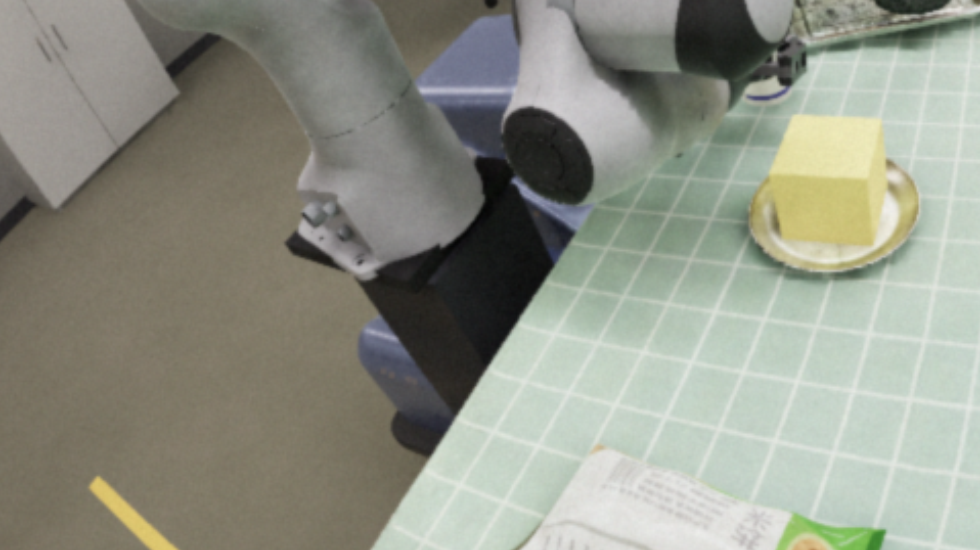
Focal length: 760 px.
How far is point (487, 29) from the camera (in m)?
1.002
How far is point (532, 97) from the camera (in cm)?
45.5
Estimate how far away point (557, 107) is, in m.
0.446
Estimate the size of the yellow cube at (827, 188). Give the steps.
Physical span ≈ 9.6 cm
Opposite edges: (825, 242), (831, 116)
Apparent span = √((831 - 825)² + (242 - 116)²) = 126 px
